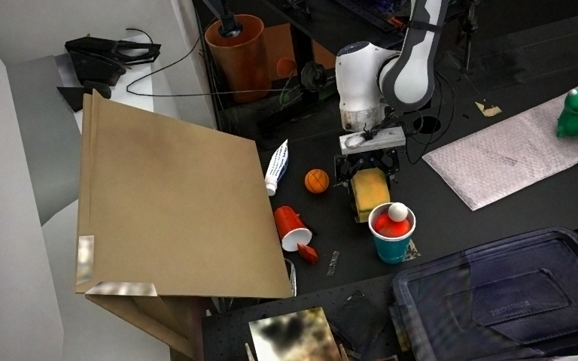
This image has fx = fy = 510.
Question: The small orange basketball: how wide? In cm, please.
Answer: 6 cm

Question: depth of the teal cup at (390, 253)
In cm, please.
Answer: 108 cm

